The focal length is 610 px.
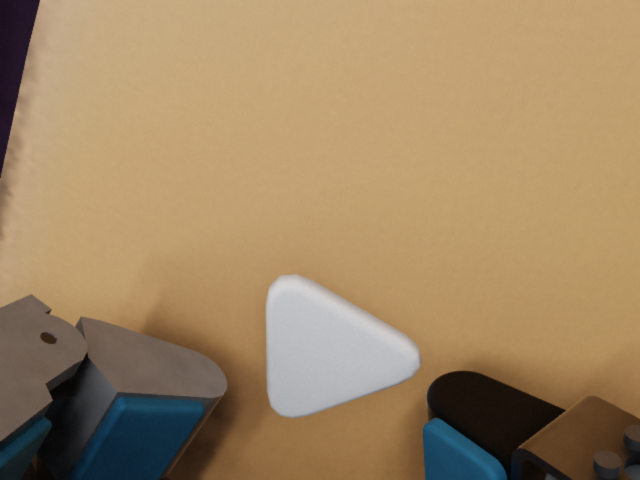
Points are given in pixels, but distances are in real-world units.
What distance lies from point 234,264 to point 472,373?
55 millimetres

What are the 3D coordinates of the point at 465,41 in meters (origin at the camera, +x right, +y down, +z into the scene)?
(0.026, -0.035, 0.108)

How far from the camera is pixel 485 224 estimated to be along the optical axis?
0.407 feet

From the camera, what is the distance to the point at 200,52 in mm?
113

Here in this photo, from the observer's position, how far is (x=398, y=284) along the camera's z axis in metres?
0.13

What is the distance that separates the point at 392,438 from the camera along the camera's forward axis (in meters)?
0.15

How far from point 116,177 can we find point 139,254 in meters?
0.02

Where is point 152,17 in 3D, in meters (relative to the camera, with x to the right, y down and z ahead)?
(-0.030, -0.040, 0.111)

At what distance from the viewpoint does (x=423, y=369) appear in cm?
14.2

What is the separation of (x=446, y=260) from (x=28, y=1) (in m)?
0.10

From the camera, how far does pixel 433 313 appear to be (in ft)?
0.44

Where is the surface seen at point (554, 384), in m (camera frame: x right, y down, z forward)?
(0.054, 0.033, 0.141)

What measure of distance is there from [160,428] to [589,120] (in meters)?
0.10

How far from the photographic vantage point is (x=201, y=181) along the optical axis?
125 millimetres

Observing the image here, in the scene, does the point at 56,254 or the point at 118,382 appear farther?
the point at 56,254

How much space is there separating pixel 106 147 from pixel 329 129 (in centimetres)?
4.5

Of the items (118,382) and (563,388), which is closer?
(118,382)

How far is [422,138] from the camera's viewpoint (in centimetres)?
11.7

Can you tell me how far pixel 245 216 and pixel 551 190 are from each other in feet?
0.20

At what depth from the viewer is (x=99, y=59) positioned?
11.5 cm

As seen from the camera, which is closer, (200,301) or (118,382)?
(118,382)
